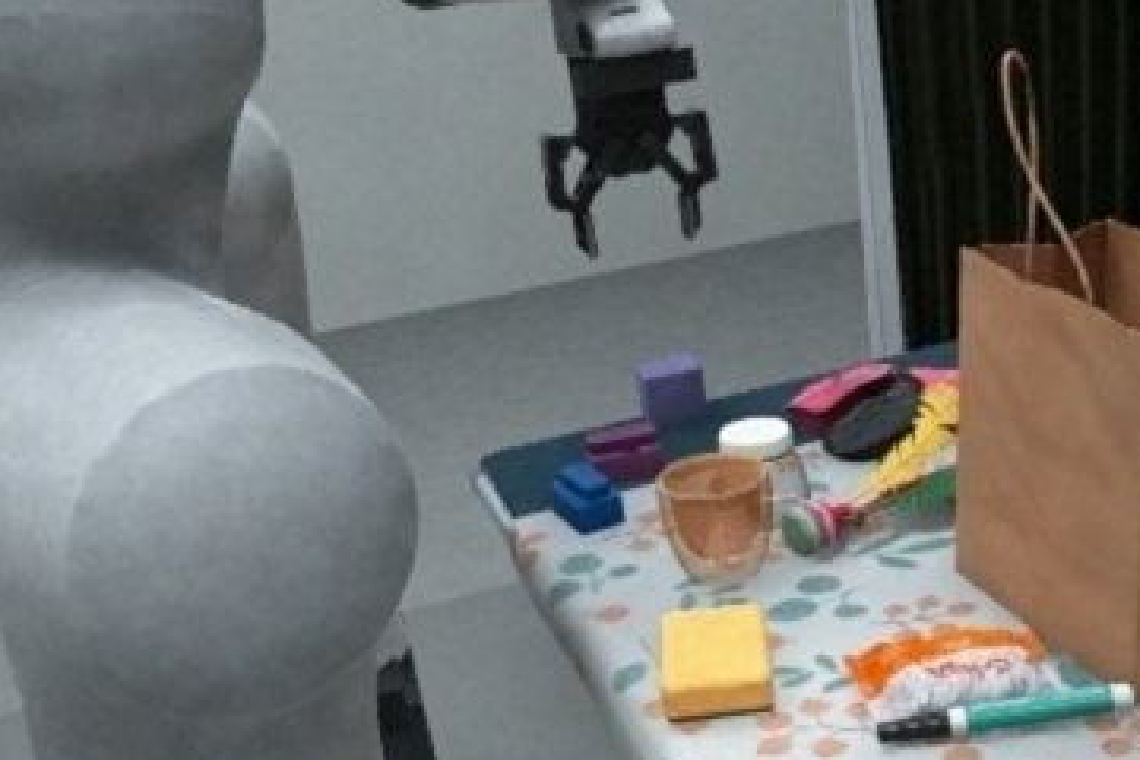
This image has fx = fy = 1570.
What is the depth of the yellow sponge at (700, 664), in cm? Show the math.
Real span ~ 6.8 cm
Endpoints: (659, 669), (769, 656)
Span in the image = sqrt((769 - 659)**2 + (669 - 656)**2) = 111 px
Depth = focal length * real span / span in the image = 1570 * 6.8 / 111 = 96.2 cm
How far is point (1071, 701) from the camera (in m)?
0.897
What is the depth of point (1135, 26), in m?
1.434
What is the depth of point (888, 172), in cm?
164.3
